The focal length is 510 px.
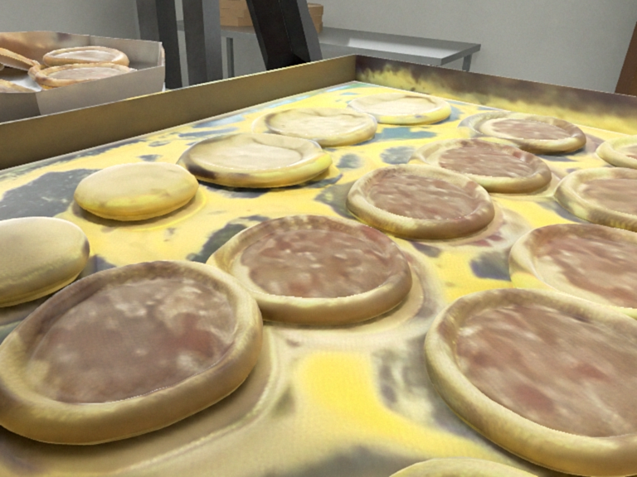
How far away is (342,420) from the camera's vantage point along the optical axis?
6.91 inches

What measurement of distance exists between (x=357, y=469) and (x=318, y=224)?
0.523 feet

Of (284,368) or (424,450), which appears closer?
(424,450)

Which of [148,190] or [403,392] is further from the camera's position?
[148,190]

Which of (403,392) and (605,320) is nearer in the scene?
(403,392)

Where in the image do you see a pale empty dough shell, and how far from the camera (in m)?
(267, 160), 0.391 m

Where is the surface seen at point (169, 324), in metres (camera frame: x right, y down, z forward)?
(-0.060, 0.035, 0.206)

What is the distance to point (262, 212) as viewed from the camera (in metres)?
0.323

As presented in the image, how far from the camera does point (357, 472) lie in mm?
157

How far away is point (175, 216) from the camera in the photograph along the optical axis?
1.038 ft

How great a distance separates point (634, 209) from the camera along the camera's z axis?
0.326 meters

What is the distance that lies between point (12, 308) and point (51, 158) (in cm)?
21.1

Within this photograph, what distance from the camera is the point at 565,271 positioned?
0.256 metres

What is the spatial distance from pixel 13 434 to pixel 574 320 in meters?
0.218

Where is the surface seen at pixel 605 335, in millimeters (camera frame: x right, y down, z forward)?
(117, 40, 208)

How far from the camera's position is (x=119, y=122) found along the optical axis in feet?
1.462

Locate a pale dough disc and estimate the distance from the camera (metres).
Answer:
[167, 183], 0.324 metres

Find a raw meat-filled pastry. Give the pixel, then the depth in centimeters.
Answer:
[502,166], 38.6 centimeters

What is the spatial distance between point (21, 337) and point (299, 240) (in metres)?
0.137

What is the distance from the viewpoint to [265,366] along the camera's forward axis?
0.651ft
